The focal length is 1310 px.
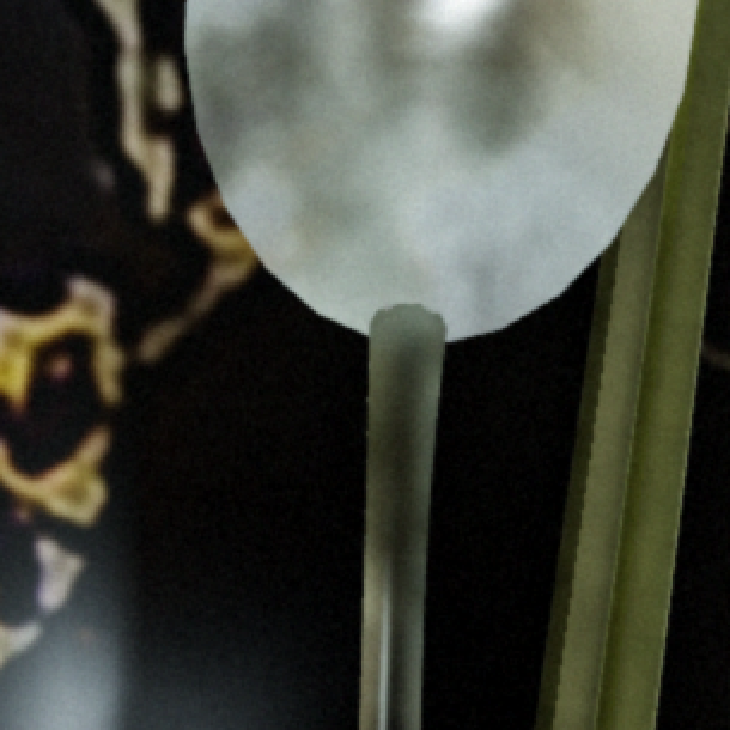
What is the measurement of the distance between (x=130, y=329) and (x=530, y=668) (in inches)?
2.28

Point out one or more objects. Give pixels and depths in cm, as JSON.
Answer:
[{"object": "metal spoon", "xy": [482, 77], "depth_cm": 10.4}]

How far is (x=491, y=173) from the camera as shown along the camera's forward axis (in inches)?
4.09

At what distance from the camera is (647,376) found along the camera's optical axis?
0.453 ft

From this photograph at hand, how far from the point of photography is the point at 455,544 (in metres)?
0.144

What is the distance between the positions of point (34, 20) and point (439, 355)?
68mm

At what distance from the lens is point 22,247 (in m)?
0.143

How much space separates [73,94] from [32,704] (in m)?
0.067

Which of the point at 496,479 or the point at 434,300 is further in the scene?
the point at 496,479

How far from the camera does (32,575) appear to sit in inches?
5.68

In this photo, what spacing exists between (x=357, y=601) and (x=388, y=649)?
1.68 inches

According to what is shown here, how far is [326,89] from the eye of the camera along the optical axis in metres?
0.103

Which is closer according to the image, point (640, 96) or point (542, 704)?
point (640, 96)

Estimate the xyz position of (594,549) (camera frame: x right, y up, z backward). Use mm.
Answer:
(24, -19, -137)

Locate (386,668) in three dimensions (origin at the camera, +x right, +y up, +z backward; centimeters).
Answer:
(0.2, -2.4, -10.2)

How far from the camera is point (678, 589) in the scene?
0.143 m

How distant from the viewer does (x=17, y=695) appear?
145 millimetres

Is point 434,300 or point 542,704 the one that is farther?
point 542,704
